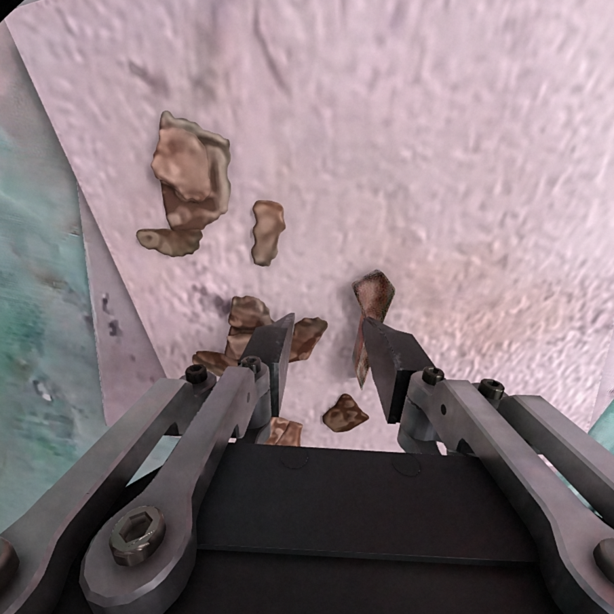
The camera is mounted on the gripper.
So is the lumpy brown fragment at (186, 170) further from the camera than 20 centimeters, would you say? No
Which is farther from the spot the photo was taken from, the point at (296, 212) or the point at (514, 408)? point at (296, 212)
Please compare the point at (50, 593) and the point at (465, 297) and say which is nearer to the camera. point at (50, 593)
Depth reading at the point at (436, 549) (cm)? 3.3
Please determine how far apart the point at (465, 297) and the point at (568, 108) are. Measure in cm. 8.9
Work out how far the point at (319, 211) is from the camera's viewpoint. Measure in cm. 14.0
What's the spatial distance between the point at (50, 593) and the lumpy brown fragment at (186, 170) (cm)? 14.0
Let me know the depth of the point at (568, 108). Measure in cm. 12.5
